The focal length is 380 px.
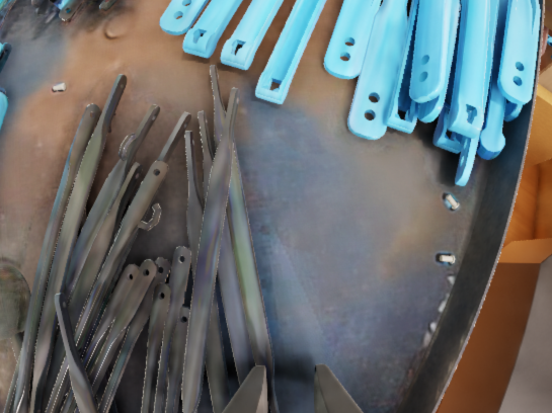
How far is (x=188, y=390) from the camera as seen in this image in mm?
101

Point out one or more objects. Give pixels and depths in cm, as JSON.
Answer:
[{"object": "blue strip", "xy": [304, 9], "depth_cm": 11.7}, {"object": "metallic strip", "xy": [255, 328], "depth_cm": 10.5}]

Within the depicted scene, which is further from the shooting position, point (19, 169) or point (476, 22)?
point (19, 169)

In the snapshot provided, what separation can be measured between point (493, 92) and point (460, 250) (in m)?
0.052

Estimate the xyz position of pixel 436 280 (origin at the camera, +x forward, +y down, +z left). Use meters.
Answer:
(0.108, 0.022, -0.049)

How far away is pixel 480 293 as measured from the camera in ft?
0.301

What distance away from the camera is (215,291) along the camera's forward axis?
0.353 feet

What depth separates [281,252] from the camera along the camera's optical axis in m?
0.111

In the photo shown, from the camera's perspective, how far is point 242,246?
0.108 m

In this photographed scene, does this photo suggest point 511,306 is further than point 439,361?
Yes

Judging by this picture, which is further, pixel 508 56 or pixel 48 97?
pixel 48 97

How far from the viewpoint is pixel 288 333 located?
0.108 m

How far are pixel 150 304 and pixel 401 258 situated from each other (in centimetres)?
7.6

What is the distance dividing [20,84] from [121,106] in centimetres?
5.1

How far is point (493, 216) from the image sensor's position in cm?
10.0

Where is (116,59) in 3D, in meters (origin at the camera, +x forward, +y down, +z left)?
(0.122, -0.053, 0.056)

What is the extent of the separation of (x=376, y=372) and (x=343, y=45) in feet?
0.337

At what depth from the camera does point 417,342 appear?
0.106 metres
